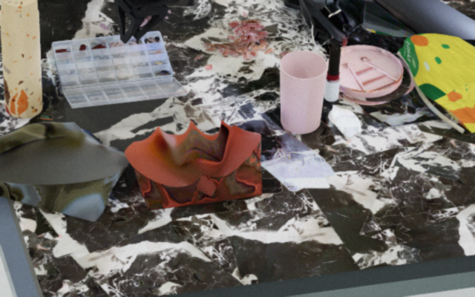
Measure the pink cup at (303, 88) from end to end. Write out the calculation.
True size ≈ 14.2 cm
Opposite edges: (303, 50), (303, 133)
Size in pixels = 133 − 50 = 83 px
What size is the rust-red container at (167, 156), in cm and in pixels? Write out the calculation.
True size ≈ 21.2 cm
Opposite edges: (134, 170), (260, 153)
Size in pixels = √((260 − 134)² + (170 − 153)²) = 127 px
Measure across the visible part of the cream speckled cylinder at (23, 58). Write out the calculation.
True size ≈ 6.5 cm
Opposite edges: (2, 59), (40, 58)
Size in pixels = √((40 − 2)² + (59 − 58)²) = 38 px
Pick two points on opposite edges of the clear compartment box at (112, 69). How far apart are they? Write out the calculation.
True size ≈ 20.2 cm
Opposite edges: (58, 75), (169, 63)
Size in pixels = √((169 − 58)² + (75 − 63)²) = 112 px
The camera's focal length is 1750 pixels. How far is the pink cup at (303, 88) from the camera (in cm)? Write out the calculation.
Distance = focal length × true size ÷ size in pixels = 1750 × 14.2 ÷ 83 = 299.4 cm
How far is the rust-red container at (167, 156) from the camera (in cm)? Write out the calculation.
Distance = focal length × true size ÷ size in pixels = 1750 × 21.2 ÷ 127 = 292.1 cm
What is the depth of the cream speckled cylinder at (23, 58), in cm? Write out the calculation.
Distance = focal length × true size ÷ size in pixels = 1750 × 6.5 ÷ 38 = 299.3 cm
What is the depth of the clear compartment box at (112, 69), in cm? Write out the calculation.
Distance = focal length × true size ÷ size in pixels = 1750 × 20.2 ÷ 112 = 315.6 cm
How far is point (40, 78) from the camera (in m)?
2.988
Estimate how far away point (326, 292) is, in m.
2.721
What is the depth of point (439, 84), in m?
3.057
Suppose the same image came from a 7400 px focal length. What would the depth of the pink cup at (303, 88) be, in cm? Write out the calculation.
Distance = focal length × true size ÷ size in pixels = 7400 × 14.2 ÷ 83 = 1266.0 cm
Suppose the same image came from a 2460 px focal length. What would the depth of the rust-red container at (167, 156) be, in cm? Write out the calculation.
Distance = focal length × true size ÷ size in pixels = 2460 × 21.2 ÷ 127 = 410.6 cm
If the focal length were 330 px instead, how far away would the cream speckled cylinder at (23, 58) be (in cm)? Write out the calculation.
Distance = focal length × true size ÷ size in pixels = 330 × 6.5 ÷ 38 = 56.4 cm
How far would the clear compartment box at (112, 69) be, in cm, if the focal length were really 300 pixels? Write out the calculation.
Distance = focal length × true size ÷ size in pixels = 300 × 20.2 ÷ 112 = 54.1 cm
